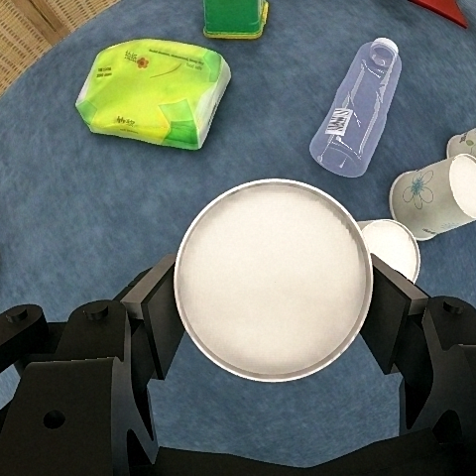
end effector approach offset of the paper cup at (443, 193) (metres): 0.093
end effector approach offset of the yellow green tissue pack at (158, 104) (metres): 0.158
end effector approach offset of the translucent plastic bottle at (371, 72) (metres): 0.156
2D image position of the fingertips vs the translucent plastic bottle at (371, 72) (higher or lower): lower
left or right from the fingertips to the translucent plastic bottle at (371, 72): right
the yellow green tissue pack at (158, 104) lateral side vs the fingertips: left
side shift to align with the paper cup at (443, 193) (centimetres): 13.9 right
